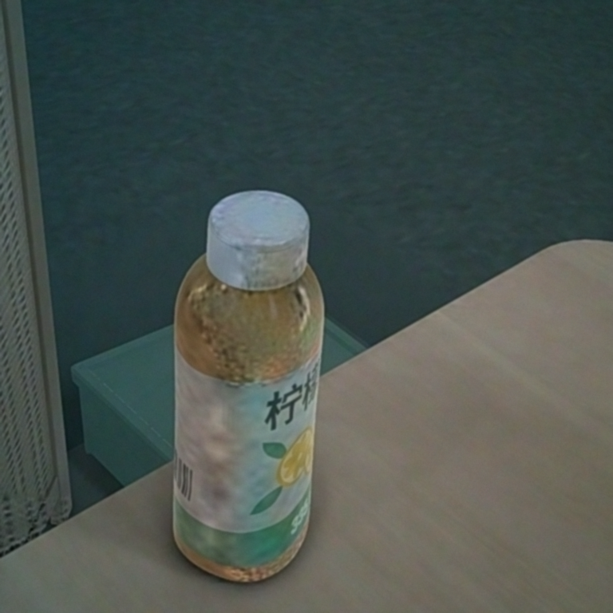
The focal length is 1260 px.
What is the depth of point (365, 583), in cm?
57.7
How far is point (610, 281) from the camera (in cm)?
76.3
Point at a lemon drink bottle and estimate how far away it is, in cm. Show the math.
Position in the image: (243, 438)
Edge pixels: (175, 413), (314, 423)
Size in the image = sqrt((314 - 175)^2 + (423 - 413)^2) = 139 px
Physical size: about 6.0 cm
Depth = focal length * physical size / size in the image = 1260 * 6.0 / 139 = 54.4 cm
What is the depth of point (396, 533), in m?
0.60
